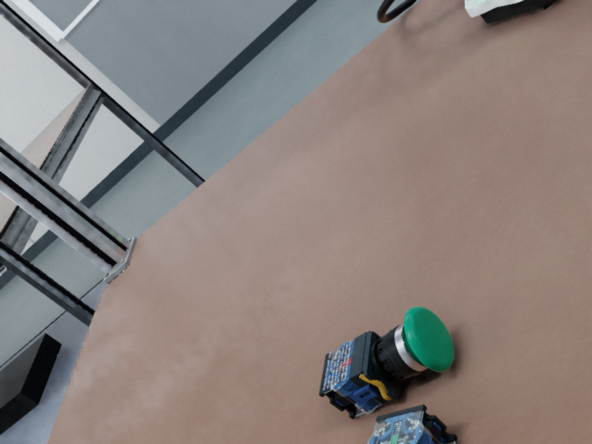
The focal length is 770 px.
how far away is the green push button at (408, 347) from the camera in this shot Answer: 44 centimetres
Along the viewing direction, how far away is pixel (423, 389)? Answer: 45 centimetres
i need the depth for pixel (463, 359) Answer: 44 centimetres
